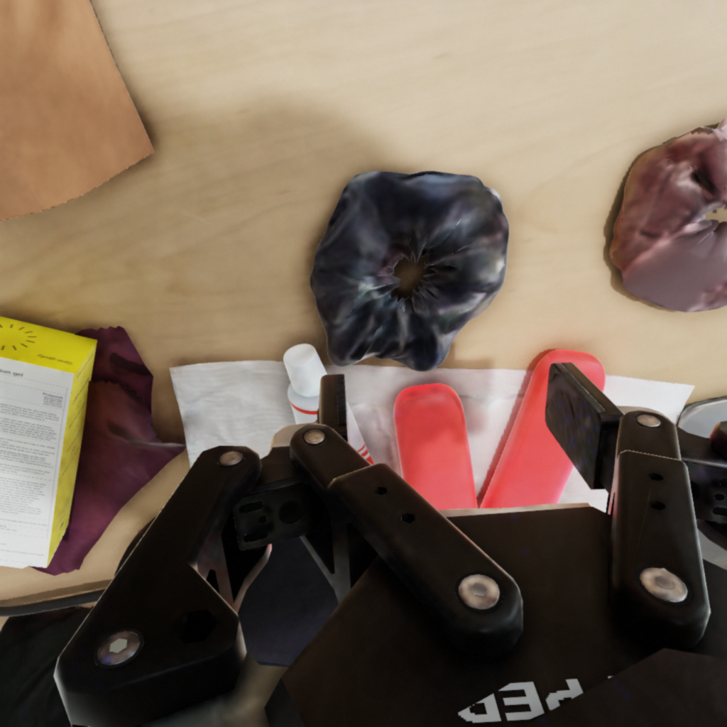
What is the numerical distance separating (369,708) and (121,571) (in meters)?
0.045

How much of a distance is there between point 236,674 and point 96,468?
258 millimetres

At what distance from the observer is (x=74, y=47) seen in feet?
0.591

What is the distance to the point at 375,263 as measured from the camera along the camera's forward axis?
0.237m

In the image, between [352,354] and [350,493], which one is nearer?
[350,493]

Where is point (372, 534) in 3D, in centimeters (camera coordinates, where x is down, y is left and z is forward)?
(2.8, -0.1, 8.8)

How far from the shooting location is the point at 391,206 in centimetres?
22.6

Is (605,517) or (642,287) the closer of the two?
(605,517)

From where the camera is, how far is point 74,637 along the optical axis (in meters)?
0.075

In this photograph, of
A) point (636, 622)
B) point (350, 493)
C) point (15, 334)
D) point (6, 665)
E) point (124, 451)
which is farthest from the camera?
point (6, 665)

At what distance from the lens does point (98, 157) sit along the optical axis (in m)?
0.189

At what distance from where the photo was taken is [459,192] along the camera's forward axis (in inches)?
9.00

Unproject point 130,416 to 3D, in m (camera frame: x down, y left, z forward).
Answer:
(0.025, 0.112, 0.260)

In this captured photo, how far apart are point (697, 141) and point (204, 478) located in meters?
0.223

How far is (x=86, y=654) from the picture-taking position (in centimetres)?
7.2

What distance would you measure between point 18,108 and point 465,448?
235 millimetres

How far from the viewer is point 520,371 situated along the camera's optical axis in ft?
0.936
